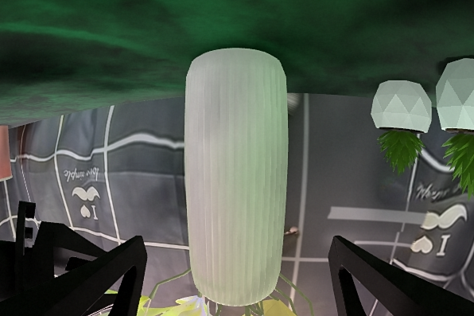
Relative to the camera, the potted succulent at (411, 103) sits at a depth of 16 cm.
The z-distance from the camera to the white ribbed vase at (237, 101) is 14 cm.
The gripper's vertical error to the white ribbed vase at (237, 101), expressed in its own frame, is 6 cm up.
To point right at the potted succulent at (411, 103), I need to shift 14 cm to the right and 6 cm up.
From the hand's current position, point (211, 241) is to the left.
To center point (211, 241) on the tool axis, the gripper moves 2 cm to the left and 3 cm down.
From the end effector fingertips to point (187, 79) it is 12 cm.
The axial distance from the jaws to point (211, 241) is 4 cm.
